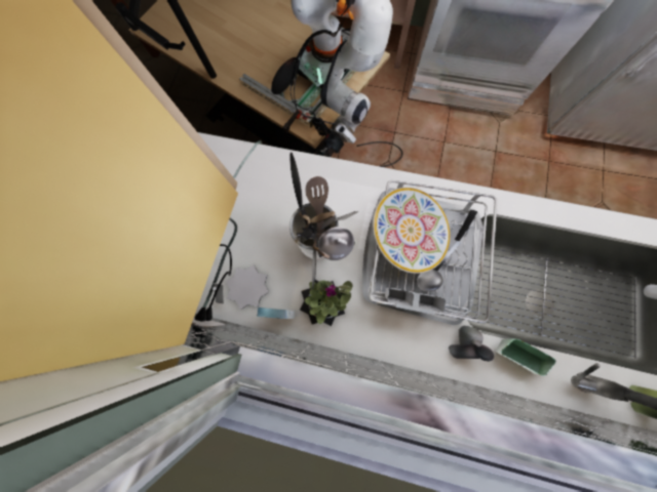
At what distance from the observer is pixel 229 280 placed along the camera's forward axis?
0.94 metres

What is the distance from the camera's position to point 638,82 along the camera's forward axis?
1.51m

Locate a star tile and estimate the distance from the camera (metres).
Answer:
[252,290], 0.932 metres

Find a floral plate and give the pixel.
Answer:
(417, 230)

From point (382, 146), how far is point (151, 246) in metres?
2.00

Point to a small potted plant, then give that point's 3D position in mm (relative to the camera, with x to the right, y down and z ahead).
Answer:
(331, 301), at (7, 154, 785)

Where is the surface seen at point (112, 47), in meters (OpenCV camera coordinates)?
(-0.190, -0.175, 0.250)

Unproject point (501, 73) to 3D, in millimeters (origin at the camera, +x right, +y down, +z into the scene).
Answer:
(1061, -1061, 1749)

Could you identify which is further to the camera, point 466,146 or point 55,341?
point 466,146

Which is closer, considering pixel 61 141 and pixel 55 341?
pixel 61 141

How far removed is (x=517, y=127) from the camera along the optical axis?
2.09 m

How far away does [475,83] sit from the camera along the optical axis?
1.86 m

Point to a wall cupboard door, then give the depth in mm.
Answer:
(163, 98), 329 mm

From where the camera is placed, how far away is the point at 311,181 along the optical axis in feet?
2.39

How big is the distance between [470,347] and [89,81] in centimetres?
93.8

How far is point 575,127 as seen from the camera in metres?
1.89

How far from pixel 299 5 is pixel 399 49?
146.3 centimetres

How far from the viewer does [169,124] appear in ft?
1.11

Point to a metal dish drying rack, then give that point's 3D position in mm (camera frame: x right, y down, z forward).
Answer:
(454, 316), at (339, 190, 769)

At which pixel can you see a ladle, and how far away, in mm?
(333, 240), 657 mm

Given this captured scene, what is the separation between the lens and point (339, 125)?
3.685 feet

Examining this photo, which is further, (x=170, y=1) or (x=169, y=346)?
(x=170, y=1)

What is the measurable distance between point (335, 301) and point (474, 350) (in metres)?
0.42
